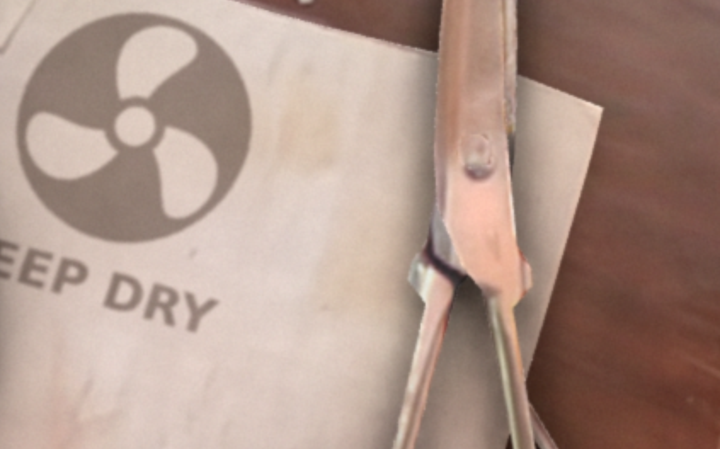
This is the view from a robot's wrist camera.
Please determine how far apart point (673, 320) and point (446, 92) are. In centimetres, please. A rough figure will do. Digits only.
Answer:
6
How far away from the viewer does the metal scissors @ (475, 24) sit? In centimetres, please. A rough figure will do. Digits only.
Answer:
13
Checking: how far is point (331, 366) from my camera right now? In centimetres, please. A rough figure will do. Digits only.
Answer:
14
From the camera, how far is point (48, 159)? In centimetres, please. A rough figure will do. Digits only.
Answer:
15
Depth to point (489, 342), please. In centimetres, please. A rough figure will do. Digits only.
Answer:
14
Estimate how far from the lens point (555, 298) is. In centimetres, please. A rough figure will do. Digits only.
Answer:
14
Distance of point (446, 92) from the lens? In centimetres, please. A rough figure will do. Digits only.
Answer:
13
